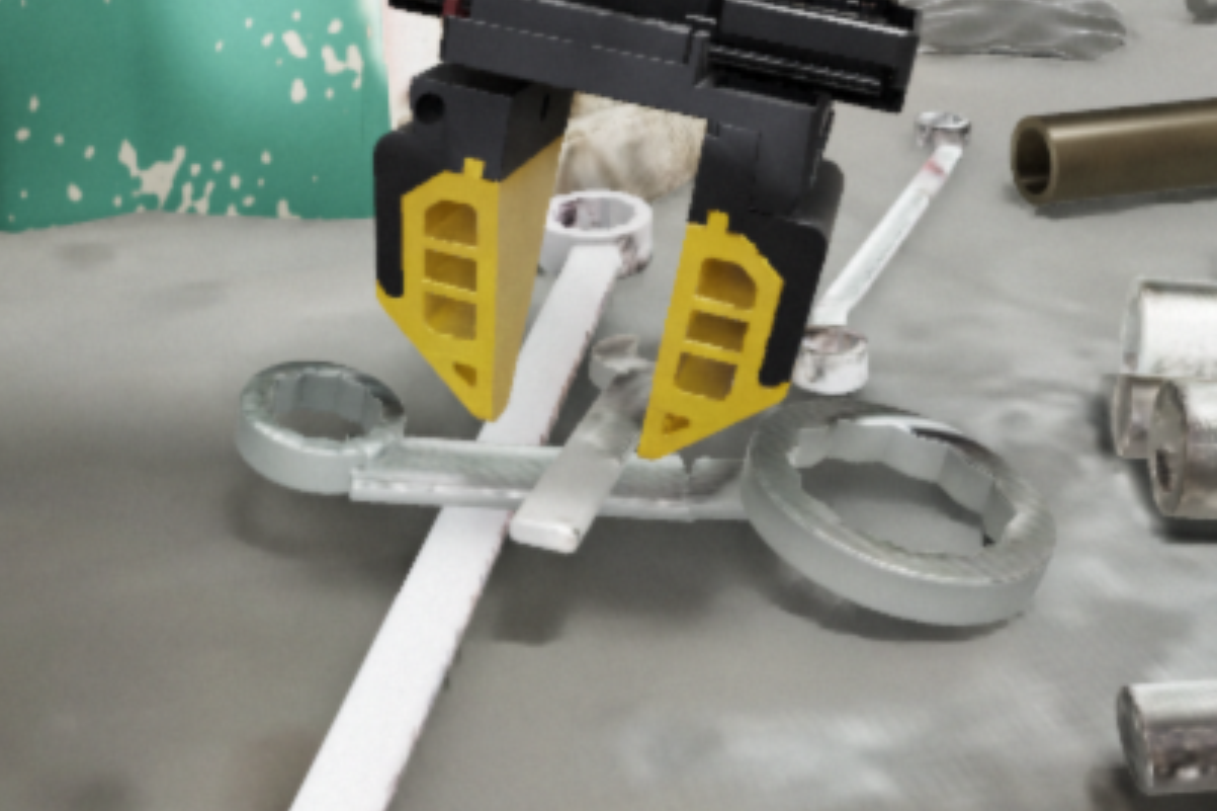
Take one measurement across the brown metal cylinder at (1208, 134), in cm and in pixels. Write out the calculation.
Physical span ≈ 2.9 cm
Edge pixels: (1204, 97), (1214, 185)
Apparent span = sqrt((1214 - 1204)^2 + (185 - 97)^2) = 89 px
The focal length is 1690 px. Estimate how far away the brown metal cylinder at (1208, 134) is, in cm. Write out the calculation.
Distance from the camera = focal length * physical span / apparent span = 1690 * 2.9 / 89 = 55.1 cm
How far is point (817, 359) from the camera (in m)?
0.431
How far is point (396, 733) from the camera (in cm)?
30.1
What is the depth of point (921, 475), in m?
0.382
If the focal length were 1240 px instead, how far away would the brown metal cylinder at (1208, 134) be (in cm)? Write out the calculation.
Distance from the camera = focal length * physical span / apparent span = 1240 * 2.9 / 89 = 40.4 cm
